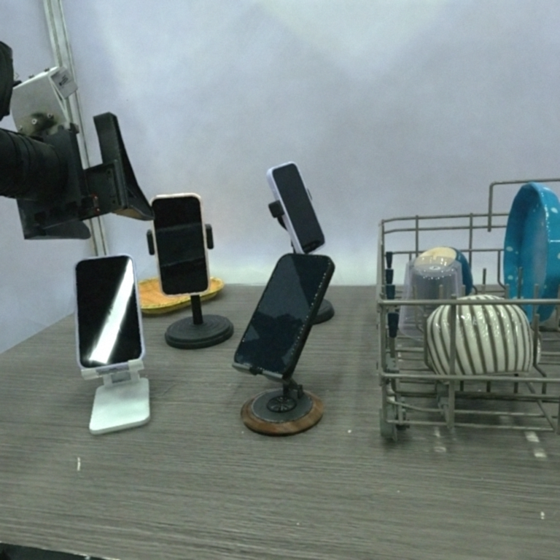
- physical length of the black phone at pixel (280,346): 15 centimeters
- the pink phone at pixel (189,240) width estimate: 7 centimeters
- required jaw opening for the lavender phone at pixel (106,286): 8 centimeters
